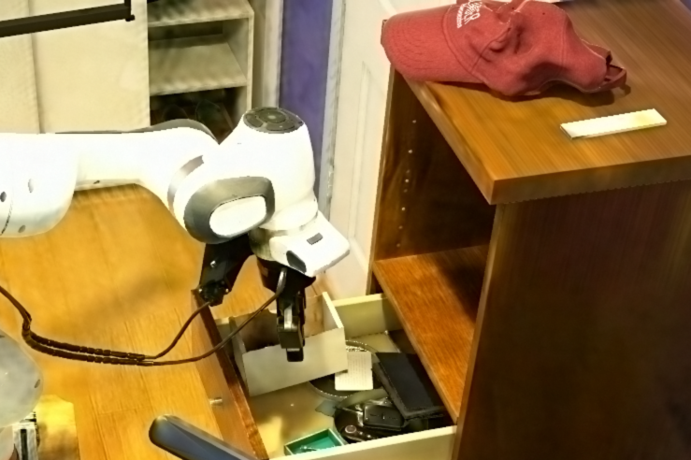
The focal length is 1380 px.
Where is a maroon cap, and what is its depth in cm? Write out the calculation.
Position in the image: (457, 37)
Edges: (383, 48), (604, 48)
Size in the image = 604 − 383 = 221 px
Physical size ≈ 26.3 cm
Distance from the camera = focal length × physical size / size in the image = 1380 × 26.3 / 221 = 164.2 cm
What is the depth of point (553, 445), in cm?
182.6
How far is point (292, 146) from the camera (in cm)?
157.7
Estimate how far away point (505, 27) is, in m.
1.58
